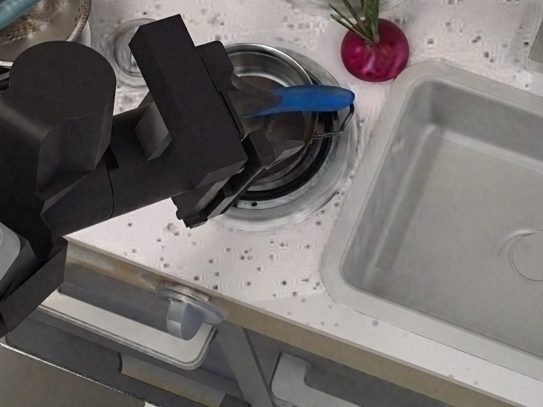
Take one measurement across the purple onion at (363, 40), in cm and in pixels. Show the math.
Physical span ~ 4.4 cm
Edges: (340, 46), (402, 31)
Span in pixels = sqrt((402 - 340)**2 + (46 - 31)**2) = 64 px
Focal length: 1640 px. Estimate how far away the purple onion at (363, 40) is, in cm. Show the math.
Depth = focal length * physical span / span in pixels = 1640 * 4.4 / 64 = 112.8 cm
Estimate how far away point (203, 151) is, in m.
0.875
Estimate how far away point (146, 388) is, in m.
1.504
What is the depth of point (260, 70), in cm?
112.4
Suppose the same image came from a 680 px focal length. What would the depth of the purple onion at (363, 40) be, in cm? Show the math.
Depth = focal length * physical span / span in pixels = 680 * 4.4 / 64 = 46.8 cm
